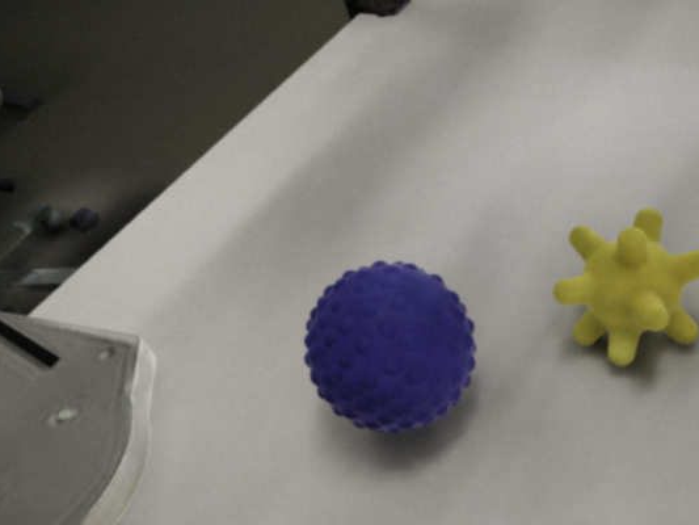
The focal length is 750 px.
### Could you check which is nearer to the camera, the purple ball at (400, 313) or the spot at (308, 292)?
The purple ball at (400, 313)

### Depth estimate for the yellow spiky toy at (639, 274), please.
0.357m

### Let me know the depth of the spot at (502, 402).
0.388m

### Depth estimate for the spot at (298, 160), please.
0.600m

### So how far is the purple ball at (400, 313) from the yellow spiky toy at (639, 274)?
0.116m

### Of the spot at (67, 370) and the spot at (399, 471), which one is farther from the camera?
The spot at (67, 370)

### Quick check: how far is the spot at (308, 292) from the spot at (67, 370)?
0.160m

